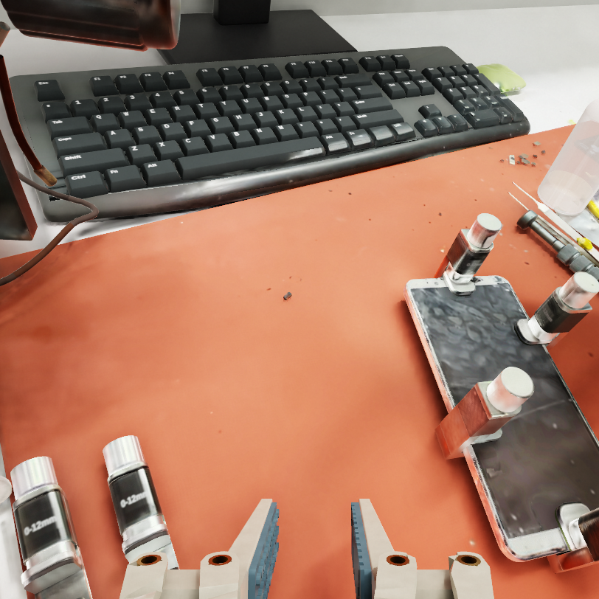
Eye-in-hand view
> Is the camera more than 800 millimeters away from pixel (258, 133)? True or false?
false
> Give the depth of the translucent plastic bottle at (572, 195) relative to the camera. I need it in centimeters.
I'd say 37.0 centimeters.
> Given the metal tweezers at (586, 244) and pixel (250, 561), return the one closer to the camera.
That's pixel (250, 561).
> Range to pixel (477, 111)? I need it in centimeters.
It's about 44.6 centimeters away.
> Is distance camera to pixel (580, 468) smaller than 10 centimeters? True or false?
false
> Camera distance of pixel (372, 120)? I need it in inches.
15.9 inches.
